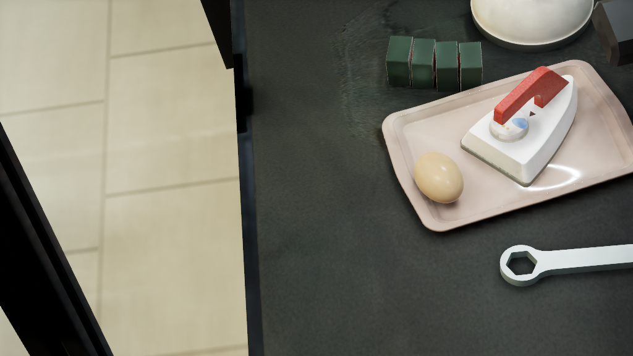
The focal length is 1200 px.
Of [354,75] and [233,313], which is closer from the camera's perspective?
[354,75]

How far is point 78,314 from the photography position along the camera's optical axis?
0.421 metres

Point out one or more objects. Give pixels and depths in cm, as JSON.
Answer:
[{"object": "dark green toy", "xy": [446, 61], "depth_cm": 117.6}, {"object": "white toy iron", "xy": [529, 125], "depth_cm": 112.3}, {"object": "toy spanner", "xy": [545, 264], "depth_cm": 105.1}]

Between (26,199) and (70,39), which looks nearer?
(26,199)

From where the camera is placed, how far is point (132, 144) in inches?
87.43

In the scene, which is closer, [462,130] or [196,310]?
[462,130]

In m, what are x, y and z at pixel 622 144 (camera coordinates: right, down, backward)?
(0.287, -0.032, -1.124)

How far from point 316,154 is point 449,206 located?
0.478 ft

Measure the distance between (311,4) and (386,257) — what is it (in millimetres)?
342

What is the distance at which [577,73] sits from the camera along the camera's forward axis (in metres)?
1.185

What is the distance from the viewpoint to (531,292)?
104.7 centimetres

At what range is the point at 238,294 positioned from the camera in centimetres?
199.1

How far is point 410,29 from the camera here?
1.259 m

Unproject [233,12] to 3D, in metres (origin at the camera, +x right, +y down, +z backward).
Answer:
(-0.090, -0.180, -1.307)

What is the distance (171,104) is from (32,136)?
26.8 cm

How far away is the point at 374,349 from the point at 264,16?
430 mm

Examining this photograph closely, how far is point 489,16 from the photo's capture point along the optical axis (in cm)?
121.4

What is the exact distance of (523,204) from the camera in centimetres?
109.1
